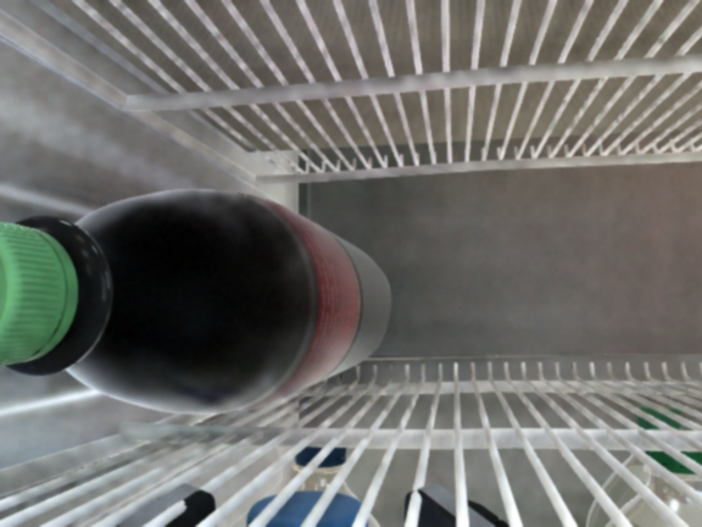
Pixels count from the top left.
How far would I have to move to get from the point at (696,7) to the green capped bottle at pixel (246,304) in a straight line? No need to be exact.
17 centimetres

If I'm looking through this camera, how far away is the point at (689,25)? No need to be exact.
21 centimetres

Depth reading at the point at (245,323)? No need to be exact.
18 centimetres

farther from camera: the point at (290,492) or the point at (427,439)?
the point at (427,439)

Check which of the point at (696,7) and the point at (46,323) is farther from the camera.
the point at (696,7)

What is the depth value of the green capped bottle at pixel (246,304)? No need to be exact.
18 centimetres

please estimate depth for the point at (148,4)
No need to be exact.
19 centimetres

